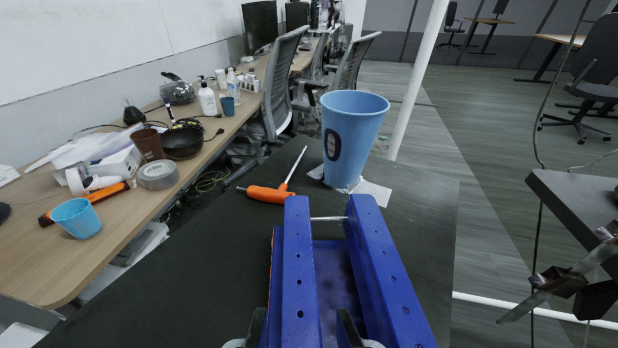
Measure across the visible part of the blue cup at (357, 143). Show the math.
Real span ~ 13.0 cm
Edges: (354, 90), (359, 177)
Span in pixels = sqrt((359 - 354)**2 + (177 - 90)**2) = 87 px
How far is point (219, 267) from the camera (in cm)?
26.2
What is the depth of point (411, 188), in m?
0.372
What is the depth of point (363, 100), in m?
0.338
